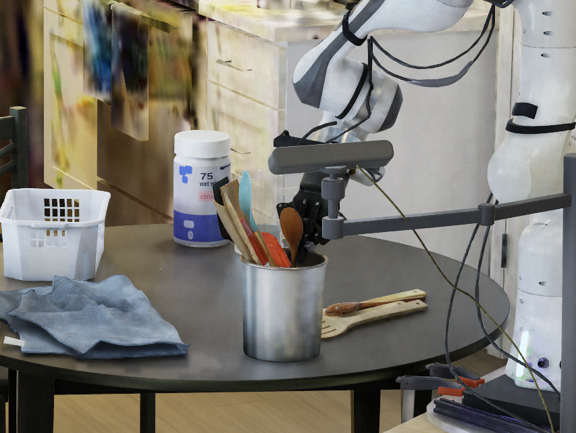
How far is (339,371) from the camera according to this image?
4277mm

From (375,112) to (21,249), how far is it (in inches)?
31.20

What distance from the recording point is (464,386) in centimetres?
406.9

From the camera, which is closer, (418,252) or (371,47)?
(371,47)

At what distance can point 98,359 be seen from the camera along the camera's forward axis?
4306mm

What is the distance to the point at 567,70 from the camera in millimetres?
4037

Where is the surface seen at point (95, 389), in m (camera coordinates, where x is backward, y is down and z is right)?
(-4.388, 0.285, -0.318)

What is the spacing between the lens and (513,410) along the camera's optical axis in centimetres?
404.3

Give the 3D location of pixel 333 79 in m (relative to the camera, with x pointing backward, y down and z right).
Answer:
(-4.305, -0.222, 0.073)

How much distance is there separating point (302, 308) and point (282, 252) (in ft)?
0.35

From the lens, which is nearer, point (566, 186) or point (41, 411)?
point (566, 186)

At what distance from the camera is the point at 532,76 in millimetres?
4054

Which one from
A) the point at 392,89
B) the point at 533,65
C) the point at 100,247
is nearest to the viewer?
the point at 533,65

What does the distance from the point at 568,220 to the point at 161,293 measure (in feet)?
3.82

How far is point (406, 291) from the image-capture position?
4.72 meters

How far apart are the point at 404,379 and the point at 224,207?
400 mm

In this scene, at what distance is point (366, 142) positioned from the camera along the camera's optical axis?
362.3cm
